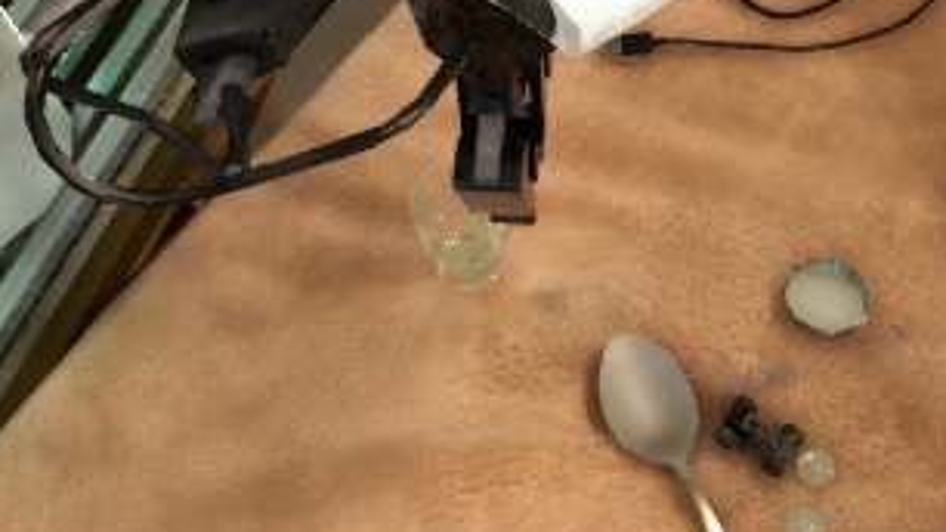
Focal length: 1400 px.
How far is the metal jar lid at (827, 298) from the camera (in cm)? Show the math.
Real size: about 4.4 cm
Edges: (782, 298), (871, 298)
Apparent size = 871 - 782 = 89 px
Distance from the camera = focal length * real size / apparent size = 1400 * 4.4 / 89 = 69.2 cm
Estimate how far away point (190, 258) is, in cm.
72.7
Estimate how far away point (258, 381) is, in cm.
68.3
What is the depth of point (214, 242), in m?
0.732
